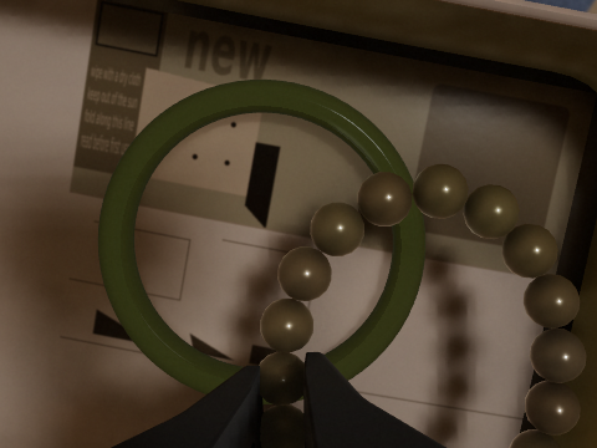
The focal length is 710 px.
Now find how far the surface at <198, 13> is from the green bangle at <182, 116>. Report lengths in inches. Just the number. 1.1
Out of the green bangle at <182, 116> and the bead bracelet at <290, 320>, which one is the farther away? green bangle
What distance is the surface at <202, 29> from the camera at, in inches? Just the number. 6.2
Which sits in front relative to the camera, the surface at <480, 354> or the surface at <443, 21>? surface at <443, 21>
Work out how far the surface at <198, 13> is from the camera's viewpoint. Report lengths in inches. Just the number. 6.3
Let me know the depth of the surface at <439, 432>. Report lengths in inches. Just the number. 6.5
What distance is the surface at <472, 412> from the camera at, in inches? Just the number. 6.5
